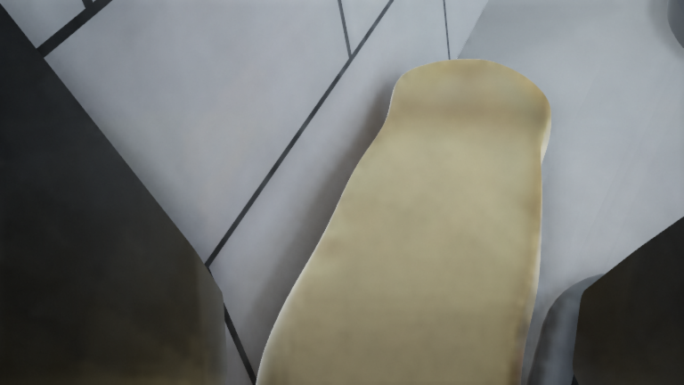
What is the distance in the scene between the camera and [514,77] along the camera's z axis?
5.44 inches

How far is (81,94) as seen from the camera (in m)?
0.07

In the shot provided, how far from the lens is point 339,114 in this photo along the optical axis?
0.418ft

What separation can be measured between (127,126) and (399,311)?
0.137 ft

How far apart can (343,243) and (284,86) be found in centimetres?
2.5

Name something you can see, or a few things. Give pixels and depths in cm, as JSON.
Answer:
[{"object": "tan bread", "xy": [387, 294], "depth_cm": 9.9}]

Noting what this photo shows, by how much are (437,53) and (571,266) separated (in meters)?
0.07

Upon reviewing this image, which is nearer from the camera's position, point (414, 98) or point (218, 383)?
point (218, 383)

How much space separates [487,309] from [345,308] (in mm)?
19

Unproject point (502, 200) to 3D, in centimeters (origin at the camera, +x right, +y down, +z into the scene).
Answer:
(2.5, 0.1, 11.3)

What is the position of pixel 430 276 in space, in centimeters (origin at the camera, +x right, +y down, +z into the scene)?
(1.2, 1.2, 10.1)

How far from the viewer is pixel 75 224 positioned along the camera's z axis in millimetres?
45

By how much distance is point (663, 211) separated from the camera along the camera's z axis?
13.6 cm

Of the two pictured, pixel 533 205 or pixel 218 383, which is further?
pixel 533 205

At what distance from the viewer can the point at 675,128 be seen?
15.2 centimetres

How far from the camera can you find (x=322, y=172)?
0.12m

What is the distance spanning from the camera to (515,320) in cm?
9.6

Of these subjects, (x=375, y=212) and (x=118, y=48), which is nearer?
(x=118, y=48)
